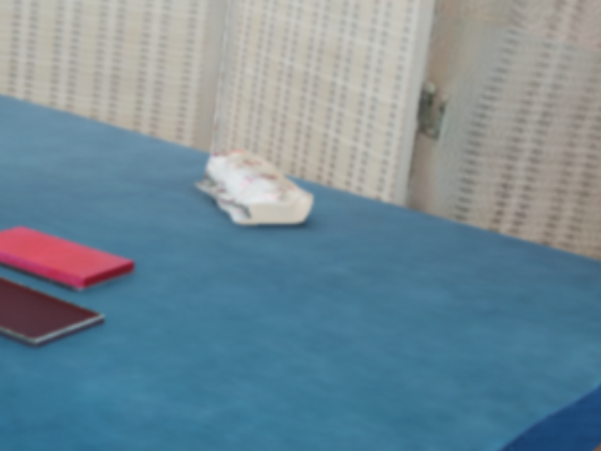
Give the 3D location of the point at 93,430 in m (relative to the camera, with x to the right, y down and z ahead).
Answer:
(-0.117, 0.117, 0.662)

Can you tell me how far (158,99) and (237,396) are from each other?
3.349ft

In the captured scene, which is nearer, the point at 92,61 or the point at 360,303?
the point at 360,303

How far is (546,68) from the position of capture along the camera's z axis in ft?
4.150

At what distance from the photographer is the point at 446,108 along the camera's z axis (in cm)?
125.2

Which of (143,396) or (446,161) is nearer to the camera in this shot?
(143,396)

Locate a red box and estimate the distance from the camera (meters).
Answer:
(76, 265), 0.906 meters

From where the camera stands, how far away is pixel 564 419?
810 mm

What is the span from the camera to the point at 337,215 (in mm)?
1203

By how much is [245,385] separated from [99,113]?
103.0 centimetres

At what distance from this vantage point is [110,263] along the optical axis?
922 mm

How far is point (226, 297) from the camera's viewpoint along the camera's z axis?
91.3 centimetres

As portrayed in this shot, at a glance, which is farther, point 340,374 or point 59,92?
point 59,92

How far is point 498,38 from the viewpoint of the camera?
125.0 cm

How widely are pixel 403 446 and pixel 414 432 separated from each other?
2.4cm

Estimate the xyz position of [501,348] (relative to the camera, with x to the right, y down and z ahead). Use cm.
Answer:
(14.9, 9.1, 89.1)

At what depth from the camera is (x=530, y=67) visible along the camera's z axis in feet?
4.141

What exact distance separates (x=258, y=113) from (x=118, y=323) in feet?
2.551
